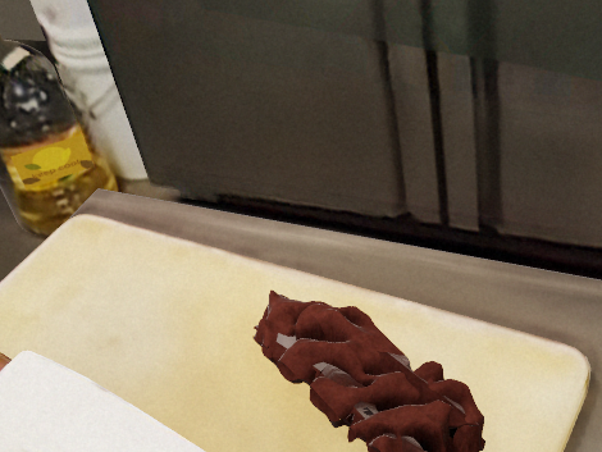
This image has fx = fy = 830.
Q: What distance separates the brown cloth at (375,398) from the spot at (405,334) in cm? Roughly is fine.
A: Just about 8 cm.
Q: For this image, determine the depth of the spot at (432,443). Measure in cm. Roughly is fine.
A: About 47 cm.
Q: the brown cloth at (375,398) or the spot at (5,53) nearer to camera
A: Should be the brown cloth at (375,398).
